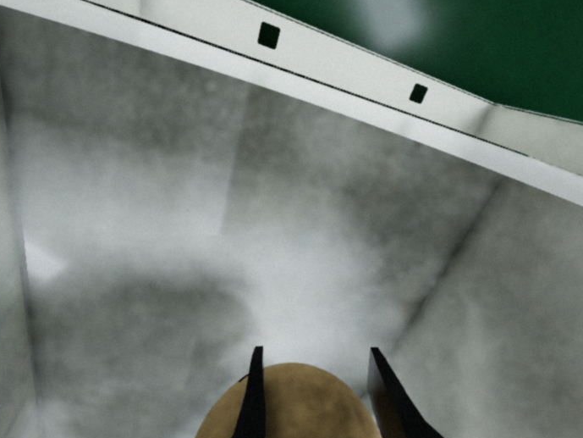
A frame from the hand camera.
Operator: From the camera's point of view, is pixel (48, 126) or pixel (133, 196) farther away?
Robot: pixel (133, 196)
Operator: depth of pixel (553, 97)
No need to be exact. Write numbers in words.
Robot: nineteen centimetres
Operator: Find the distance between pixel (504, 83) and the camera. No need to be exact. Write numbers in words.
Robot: seventeen centimetres
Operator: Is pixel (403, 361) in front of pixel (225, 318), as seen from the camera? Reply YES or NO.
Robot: NO
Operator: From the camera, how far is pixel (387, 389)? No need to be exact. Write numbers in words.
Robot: ten centimetres
